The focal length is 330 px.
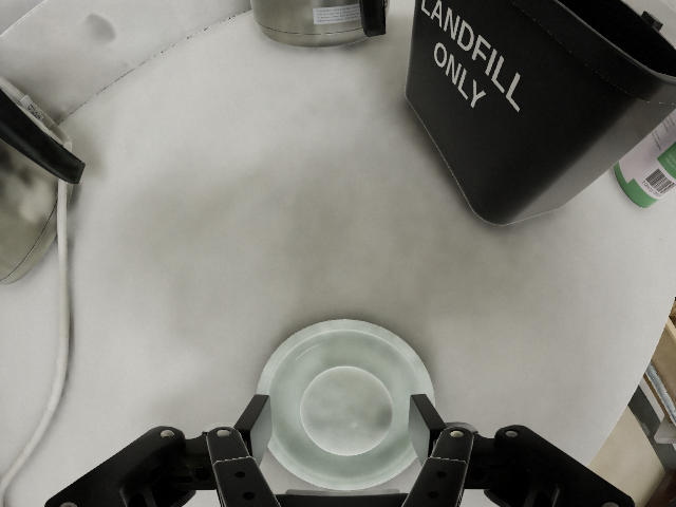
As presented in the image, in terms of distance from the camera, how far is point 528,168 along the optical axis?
6.11 inches

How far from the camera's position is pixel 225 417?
0.179 meters

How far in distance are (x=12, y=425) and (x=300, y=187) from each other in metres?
0.348

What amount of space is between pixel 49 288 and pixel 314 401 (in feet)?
0.855

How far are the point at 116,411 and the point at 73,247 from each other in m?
0.148

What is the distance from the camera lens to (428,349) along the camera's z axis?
196 mm

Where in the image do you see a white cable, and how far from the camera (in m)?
(27, 451), 0.145 m

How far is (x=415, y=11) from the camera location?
0.189 m

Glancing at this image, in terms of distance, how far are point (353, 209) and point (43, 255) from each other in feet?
0.957

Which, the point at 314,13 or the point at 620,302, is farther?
the point at 314,13

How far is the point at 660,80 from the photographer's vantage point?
6.8cm

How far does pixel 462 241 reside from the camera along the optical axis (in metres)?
0.223

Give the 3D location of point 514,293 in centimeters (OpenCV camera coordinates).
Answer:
(12.6, 2.8, 20.9)

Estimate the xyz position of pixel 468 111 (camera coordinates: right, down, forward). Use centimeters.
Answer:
(8.3, -9.1, 18.4)

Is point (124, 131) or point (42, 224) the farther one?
point (124, 131)

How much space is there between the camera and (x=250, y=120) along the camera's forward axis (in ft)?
0.879

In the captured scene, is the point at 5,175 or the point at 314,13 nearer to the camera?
the point at 5,175

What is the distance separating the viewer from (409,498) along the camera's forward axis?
2.29 inches
